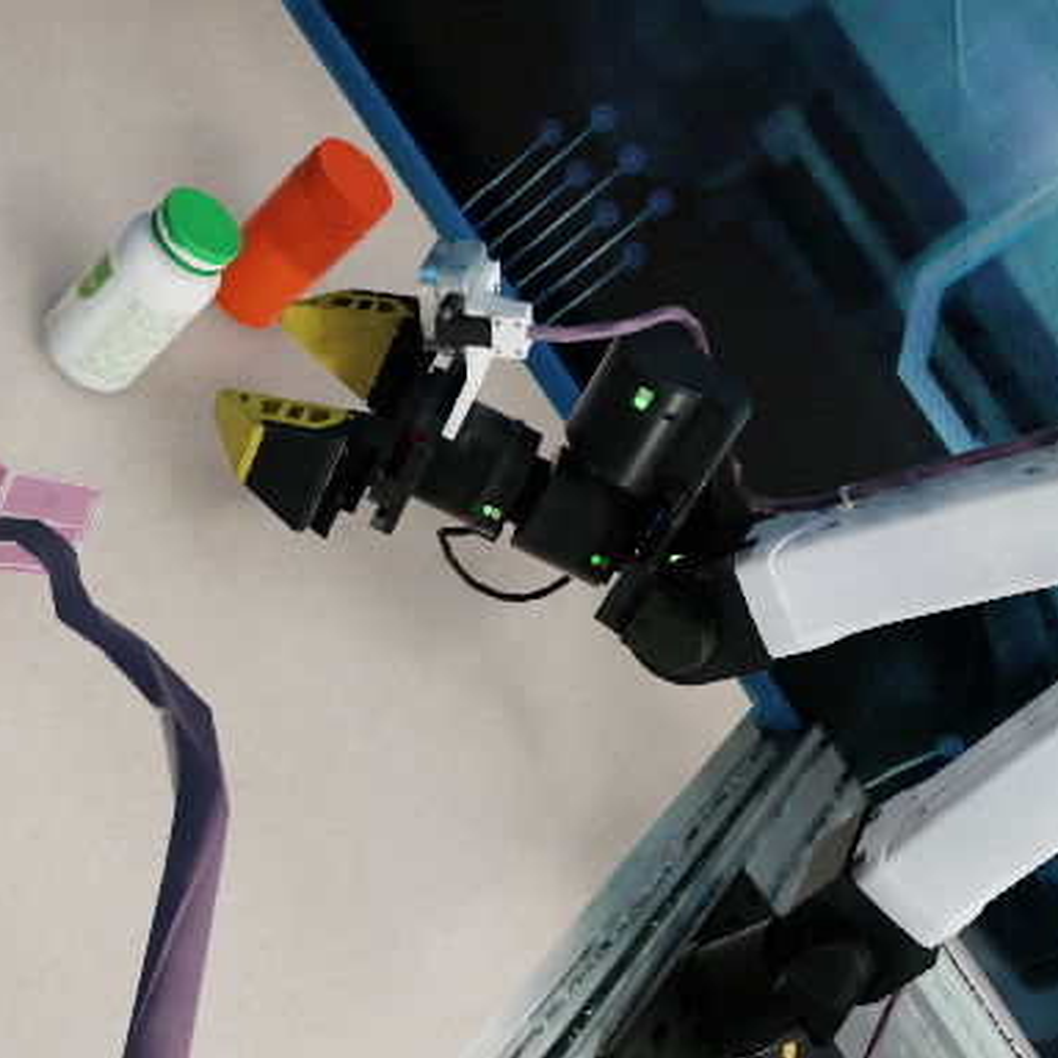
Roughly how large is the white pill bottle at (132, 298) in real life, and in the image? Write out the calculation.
Actual span ~ 11.2 cm
Edge pixels: (62, 369), (223, 208)
Span in pixels = sqrt((223 - 62)**2 + (369 - 208)**2) = 228 px
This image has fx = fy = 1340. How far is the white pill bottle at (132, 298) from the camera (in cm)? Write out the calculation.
Distance from the camera = focal length * actual span / span in pixels = 1340 * 11.2 / 228 = 65.8 cm
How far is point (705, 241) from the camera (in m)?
0.955
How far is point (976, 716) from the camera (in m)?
0.962
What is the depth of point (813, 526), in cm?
60.6
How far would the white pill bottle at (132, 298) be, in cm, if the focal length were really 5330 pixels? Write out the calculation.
Distance from the camera = focal length * actual span / span in pixels = 5330 * 11.2 / 228 = 261.8 cm
